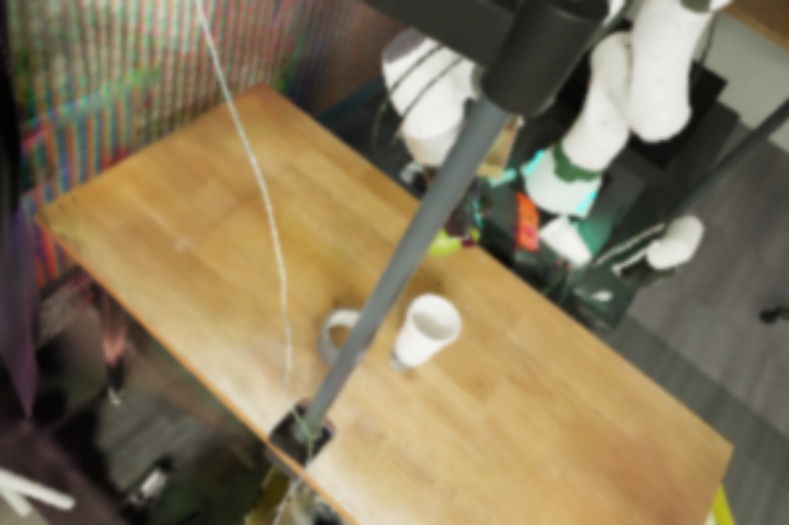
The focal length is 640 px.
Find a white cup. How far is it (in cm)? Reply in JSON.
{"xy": [426, 320], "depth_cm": 112.2}
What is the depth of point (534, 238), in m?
1.46
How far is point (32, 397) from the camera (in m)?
1.75
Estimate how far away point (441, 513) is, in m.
0.99
